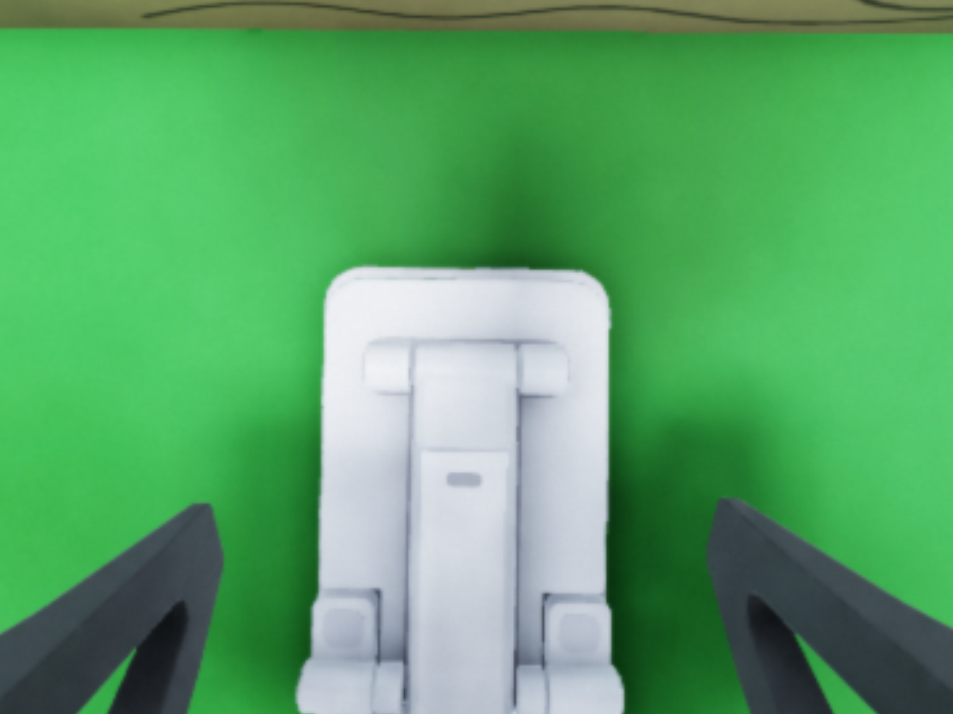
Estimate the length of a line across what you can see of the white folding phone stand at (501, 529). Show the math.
Actual size ~ 6.4 cm
Edge pixels: (318, 529), (605, 529)
Apparent size = 605 - 318 = 287 px
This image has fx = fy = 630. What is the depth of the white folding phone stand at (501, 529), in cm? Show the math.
Depth = focal length * actual size / apparent size = 630 * 6.4 / 287 = 14.0 cm
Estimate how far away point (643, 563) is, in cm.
15.0
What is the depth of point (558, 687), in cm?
13.2
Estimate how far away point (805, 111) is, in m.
0.15
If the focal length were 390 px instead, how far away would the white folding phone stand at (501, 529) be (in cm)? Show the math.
Depth = focal length * actual size / apparent size = 390 * 6.4 / 287 = 8.7 cm
